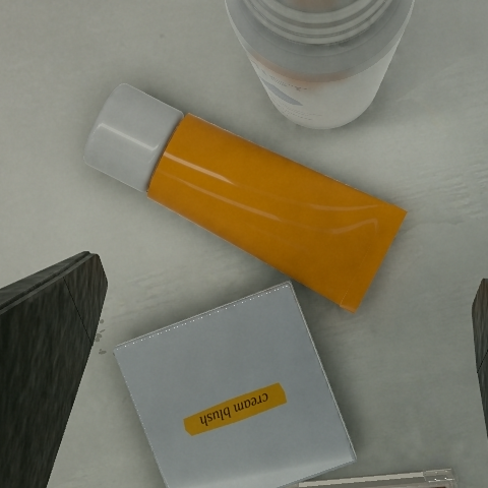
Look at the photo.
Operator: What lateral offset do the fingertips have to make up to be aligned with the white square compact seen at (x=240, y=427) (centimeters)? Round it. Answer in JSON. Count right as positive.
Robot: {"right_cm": -2}
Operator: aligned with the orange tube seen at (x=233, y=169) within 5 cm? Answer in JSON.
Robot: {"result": false}
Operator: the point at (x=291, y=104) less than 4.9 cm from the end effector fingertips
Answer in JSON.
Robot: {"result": false}
